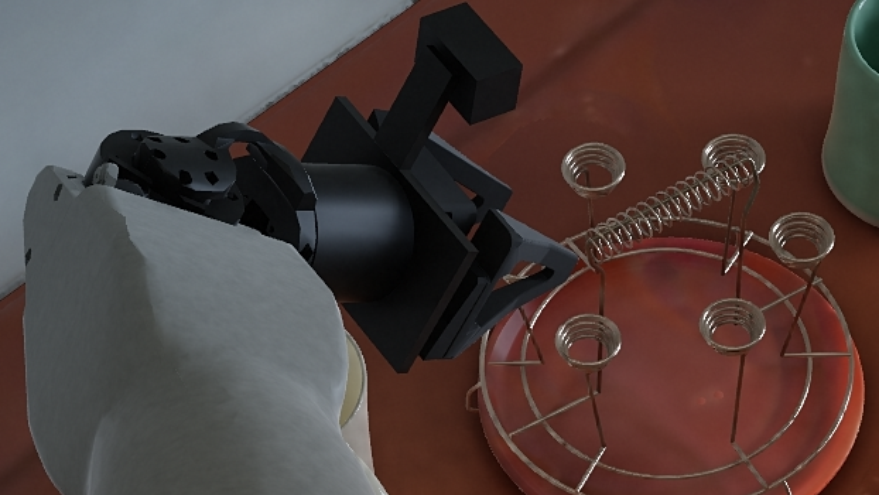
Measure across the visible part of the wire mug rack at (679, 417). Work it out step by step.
Physical size: about 17.8 cm
Edges: (480, 354), (849, 332)
Size in pixels = sqrt((849 - 480)^2 + (354 - 332)^2) = 370 px
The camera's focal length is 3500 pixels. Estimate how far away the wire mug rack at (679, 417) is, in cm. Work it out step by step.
Distance from the camera = focal length * physical size / size in pixels = 3500 * 17.8 / 370 = 168.4 cm
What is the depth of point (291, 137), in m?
1.802
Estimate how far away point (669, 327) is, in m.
1.709
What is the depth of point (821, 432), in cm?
166.4
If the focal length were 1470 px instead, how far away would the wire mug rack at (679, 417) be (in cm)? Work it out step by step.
Distance from the camera = focal length * physical size / size in pixels = 1470 * 17.8 / 370 = 70.7 cm
